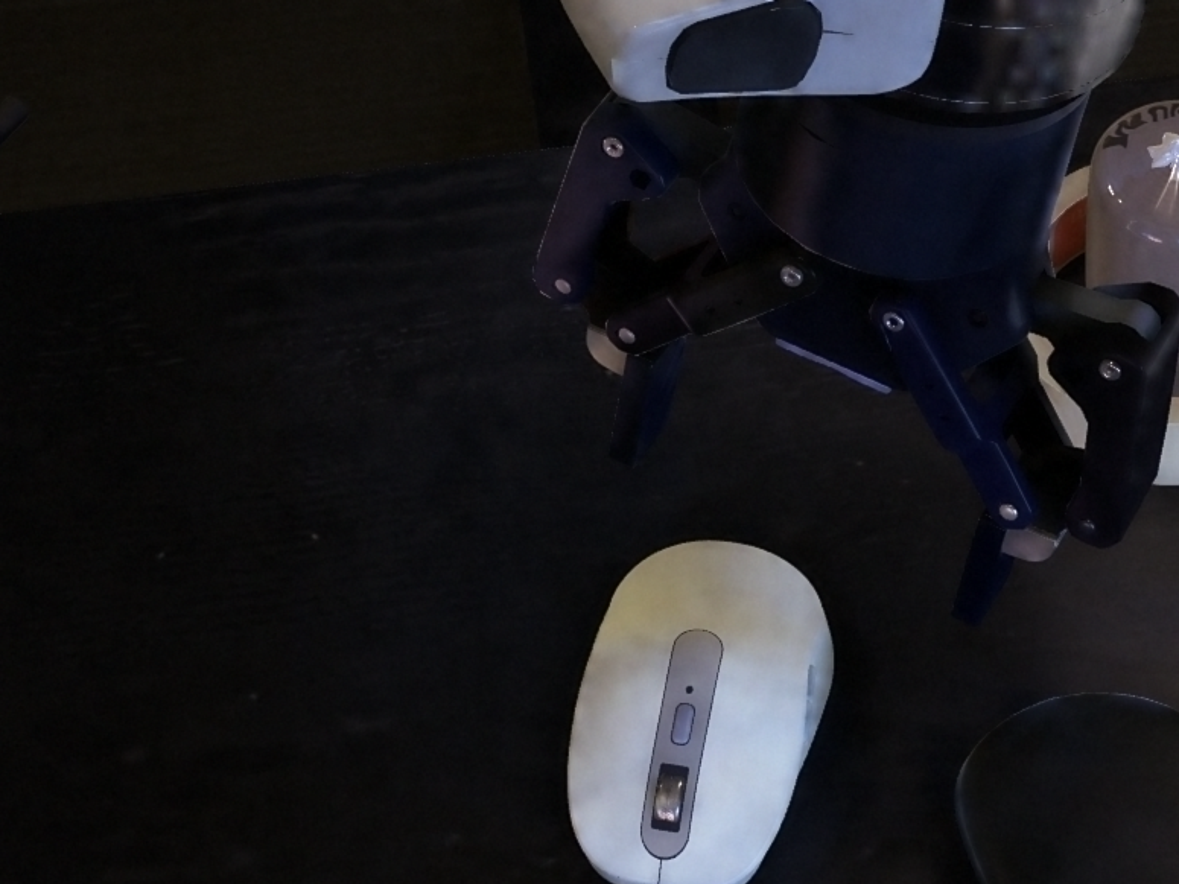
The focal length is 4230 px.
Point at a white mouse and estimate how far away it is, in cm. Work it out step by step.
Position in the image: (651, 773)
Edges: (582, 681), (806, 756)
Apparent size = √((806 - 582)² + (756 - 681)²) = 236 px
Real size ≈ 6.1 cm
Distance = focal length × real size / apparent size = 4230 × 6.1 / 236 = 109.3 cm
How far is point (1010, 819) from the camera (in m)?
1.053
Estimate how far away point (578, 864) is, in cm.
109.7
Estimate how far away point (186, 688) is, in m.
1.131
